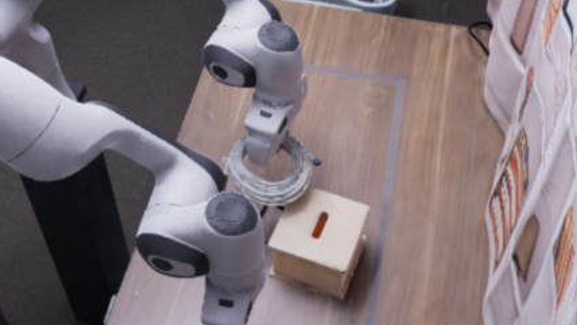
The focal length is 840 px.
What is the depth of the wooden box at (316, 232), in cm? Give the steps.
Actual span ≈ 18.5 cm
Opposite edges: (299, 287), (330, 193)
Span in pixels = √((330 - 299)² + (287 - 193)²) = 99 px
Depth = focal length · actual span / span in pixels = 840 · 18.5 / 99 = 157.0 cm
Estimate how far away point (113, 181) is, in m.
2.79
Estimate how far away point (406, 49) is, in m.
2.02
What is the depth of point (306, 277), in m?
1.56
